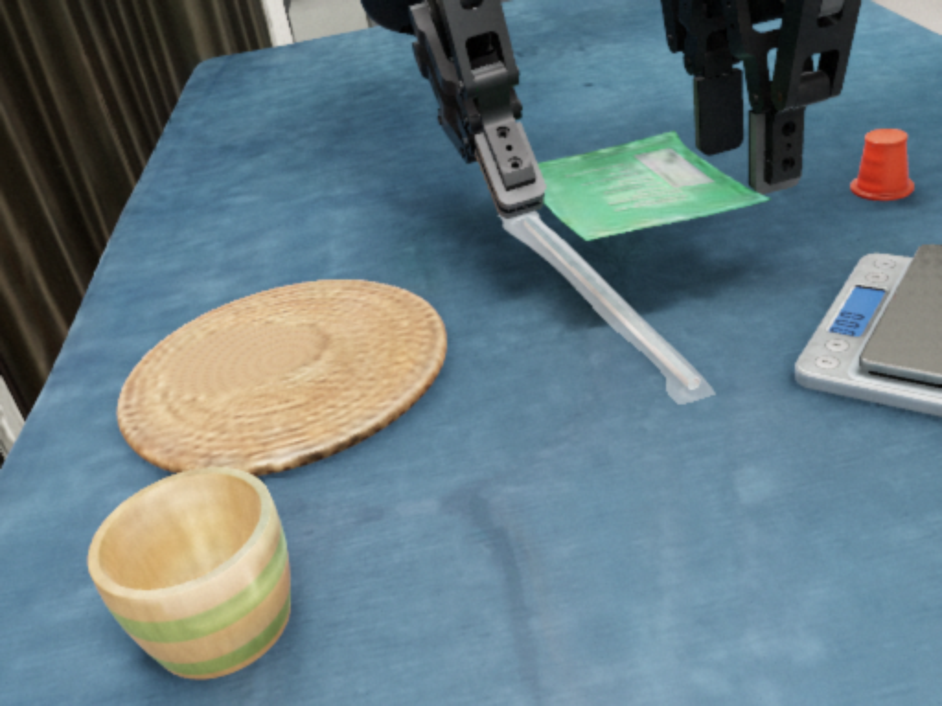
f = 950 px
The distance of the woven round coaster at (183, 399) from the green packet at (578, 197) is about 20.3 centimeters.
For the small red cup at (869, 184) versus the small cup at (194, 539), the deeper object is the small red cup.
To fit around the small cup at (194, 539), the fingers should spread 5.5 centimeters.
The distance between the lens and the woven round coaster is 43.8 centimeters.
